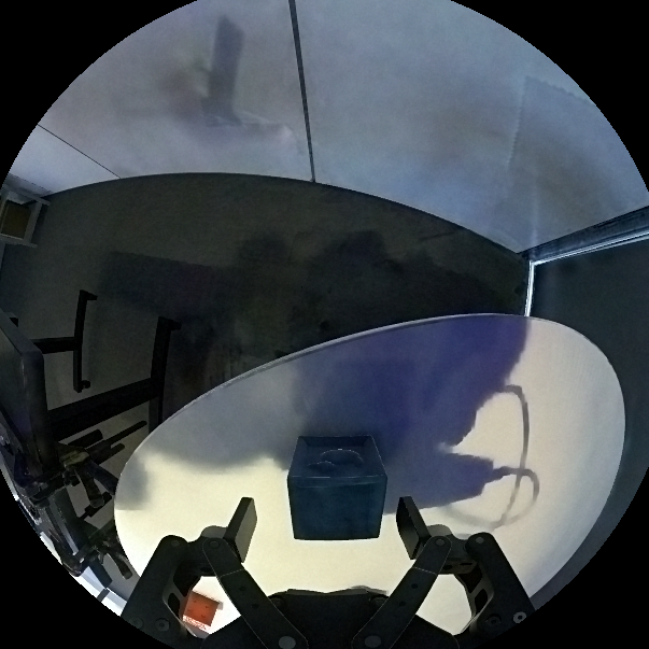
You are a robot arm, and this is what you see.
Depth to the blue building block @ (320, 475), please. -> About 11.8 centimeters
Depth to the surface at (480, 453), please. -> About 16.0 centimeters
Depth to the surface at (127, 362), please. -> About 93.1 centimeters
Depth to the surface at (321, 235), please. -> About 89.9 centimeters
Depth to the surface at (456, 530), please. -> About 16.1 centimeters
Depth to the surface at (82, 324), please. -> About 83.4 centimeters
